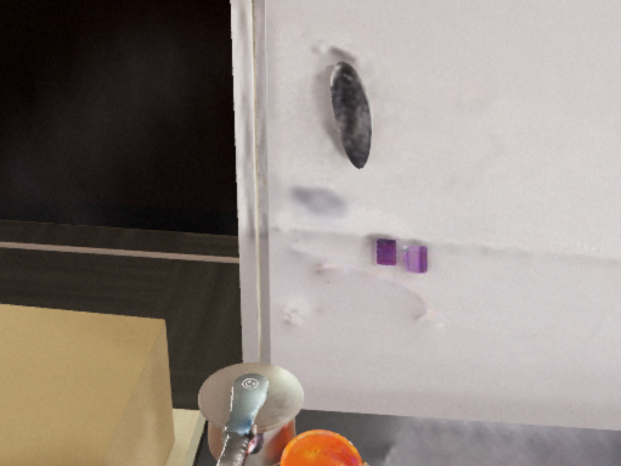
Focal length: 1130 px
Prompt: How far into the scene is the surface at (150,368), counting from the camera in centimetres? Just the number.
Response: 209

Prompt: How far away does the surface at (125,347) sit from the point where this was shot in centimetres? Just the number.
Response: 209

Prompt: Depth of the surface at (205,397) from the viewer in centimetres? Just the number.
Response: 150

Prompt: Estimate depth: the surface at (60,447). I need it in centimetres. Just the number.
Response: 187

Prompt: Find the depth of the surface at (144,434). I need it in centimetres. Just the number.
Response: 208

